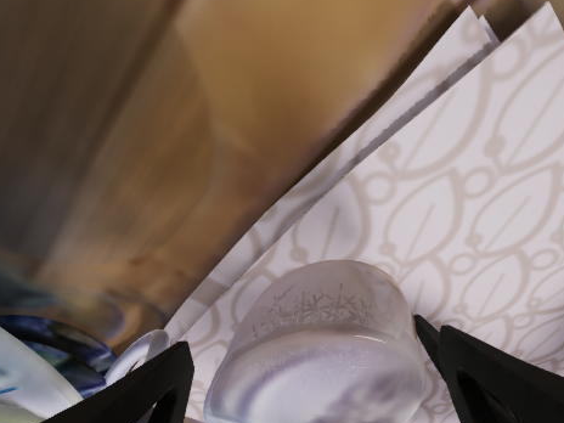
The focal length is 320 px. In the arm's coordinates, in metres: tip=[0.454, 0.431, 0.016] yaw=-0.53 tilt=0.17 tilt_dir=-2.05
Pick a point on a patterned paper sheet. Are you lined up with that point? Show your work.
Patterned paper sheet: pixel (452, 56)
Going straight down, the gripper lands at: (311, 270)
Offset right in the picture ≈ 0.052 m
Offset up in the picture ≈ 0.086 m
Picture right, in the arm's axes = (cos(yaw), sin(yaw)) = (cos(-0.53), sin(-0.53)) = (0.863, -0.506)
Picture up, in the arm's axes = (-sin(yaw), cos(yaw)) = (0.506, 0.863)
Move = offset right × picture right + offset up × picture up = 0.052 × (0.863, -0.506) + 0.086 × (0.506, 0.863) = (0.088, 0.048) m
New position = tip + move = (0.454, 0.431) + (0.088, 0.048) = (0.542, 0.479) m
Distance to move = √(0.088² + 0.048²) = 0.100 m
Lined up (within 0.02 m)? 0.100 ≥ 0.02, so no
